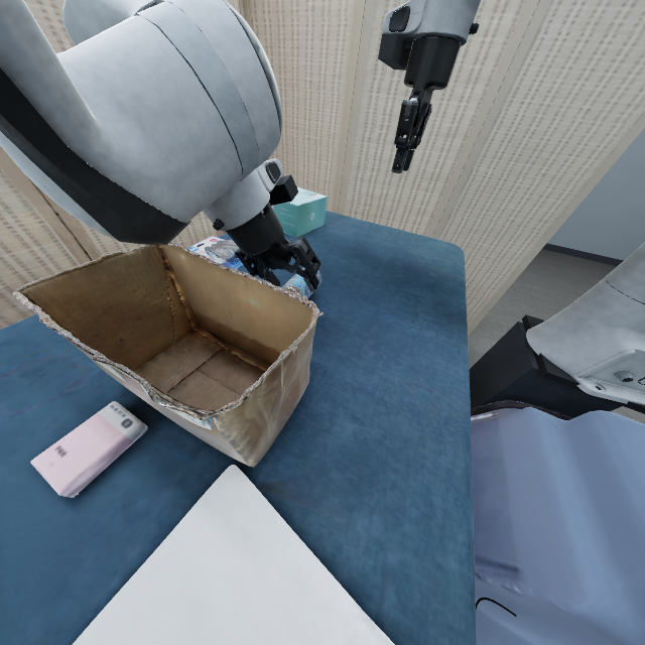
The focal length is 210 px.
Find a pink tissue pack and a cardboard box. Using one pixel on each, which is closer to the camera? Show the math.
Pink tissue pack: at (84, 456), depth ≈ 21.4 cm
Cardboard box: at (231, 326), depth ≈ 31.8 cm
Depths: 21.4 < 31.8
Closer to the camera: pink tissue pack
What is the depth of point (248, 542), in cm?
19.1
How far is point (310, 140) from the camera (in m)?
1.06
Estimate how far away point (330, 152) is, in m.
1.05
